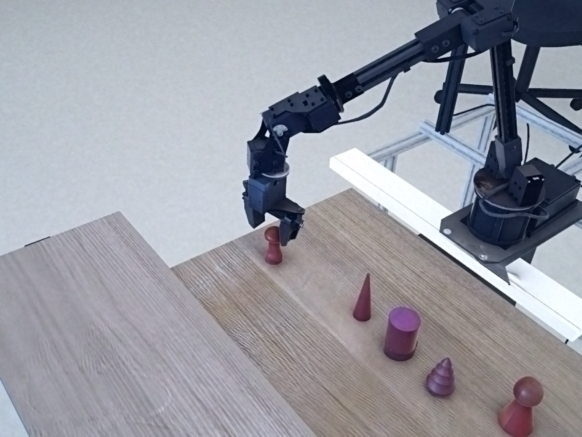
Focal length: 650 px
farther from viewpoint the purple-topped cylinder at (398, 321) vs the spot at (199, 348):
purple-topped cylinder at (398, 321)
the smooth pointed cone at (364, 309) observed depth (cm):
83.5
closest to lens, the red pawn at (509, 419) or the red knob-headed peg at (271, 257):
red pawn
camera distance difference the spot at (504, 206) vs the spot at (396, 73) (cm):
14.7
the spot at (244, 266) vs the spot at (341, 105) depth delta (cm):
14.2
the spot at (133, 289) observed depth (cm):
69.7
